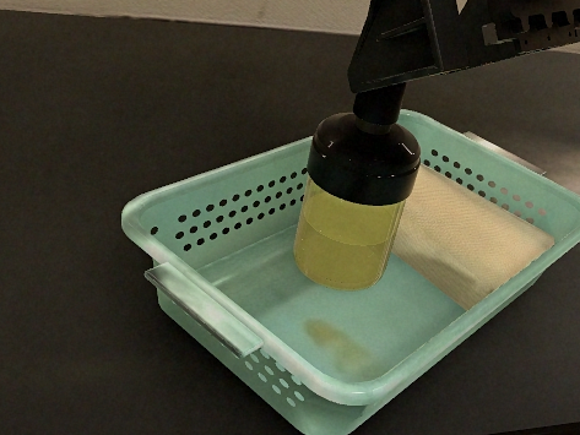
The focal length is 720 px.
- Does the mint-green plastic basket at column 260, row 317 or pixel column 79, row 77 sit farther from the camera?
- pixel column 79, row 77
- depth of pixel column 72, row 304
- approx. 40.9 centimetres
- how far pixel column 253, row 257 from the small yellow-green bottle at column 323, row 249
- approx. 5.4 centimetres
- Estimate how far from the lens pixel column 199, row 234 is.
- approx. 43.8 centimetres
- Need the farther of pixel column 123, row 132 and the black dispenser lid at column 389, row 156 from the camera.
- pixel column 123, row 132
